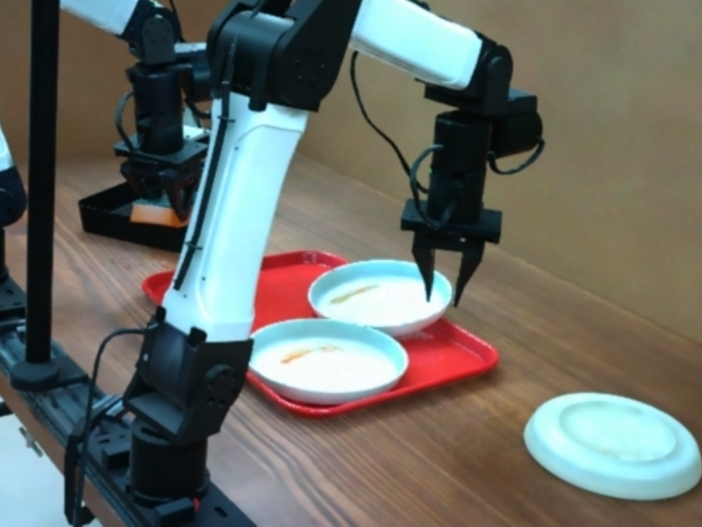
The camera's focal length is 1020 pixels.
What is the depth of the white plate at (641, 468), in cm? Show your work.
Physical span: about 17.9 cm
Opposite edges: (526, 424), (701, 468)
Span in the image = sqrt((701 - 526)^2 + (468 - 424)^2) = 180 px
Depth = focal length * physical span / span in the image = 1020 * 17.9 / 180 = 101.4 cm
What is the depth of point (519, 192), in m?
1.588
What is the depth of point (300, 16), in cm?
77.1
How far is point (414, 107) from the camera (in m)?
1.763
